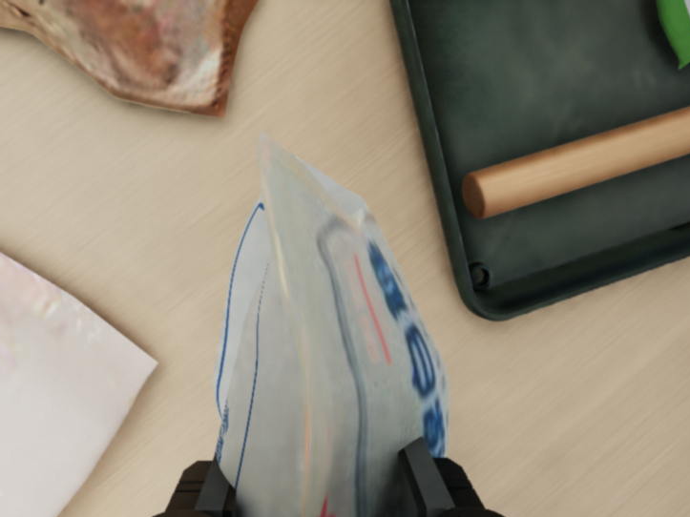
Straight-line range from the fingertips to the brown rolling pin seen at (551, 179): 234 mm.
